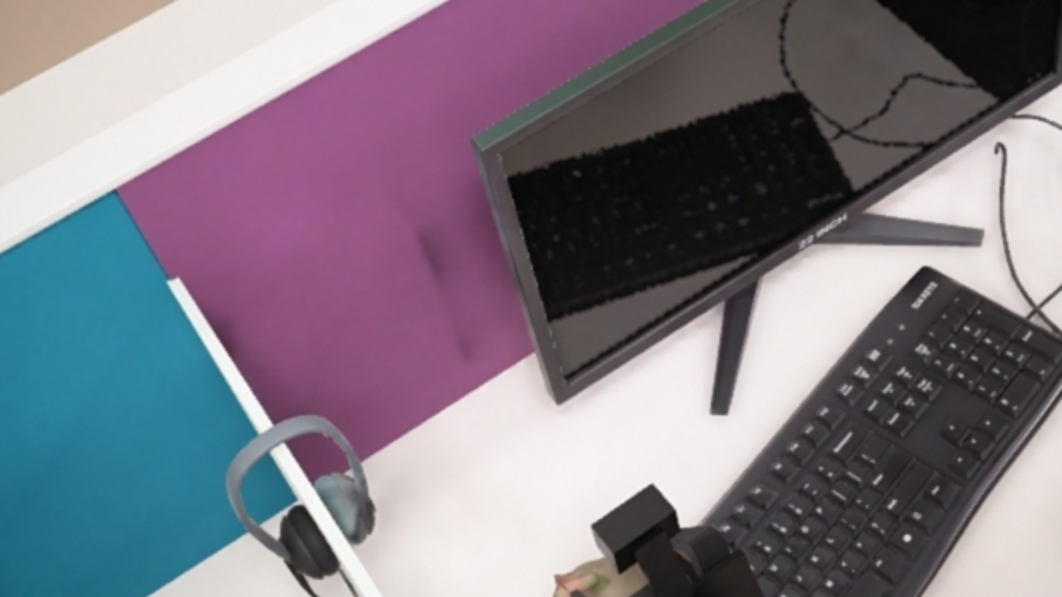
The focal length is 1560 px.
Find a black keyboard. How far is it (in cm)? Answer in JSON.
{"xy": [839, 528], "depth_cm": 114.1}
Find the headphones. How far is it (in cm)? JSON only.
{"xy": [353, 502], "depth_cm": 103.7}
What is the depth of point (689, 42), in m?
0.985
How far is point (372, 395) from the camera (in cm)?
121.8
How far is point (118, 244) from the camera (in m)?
0.979
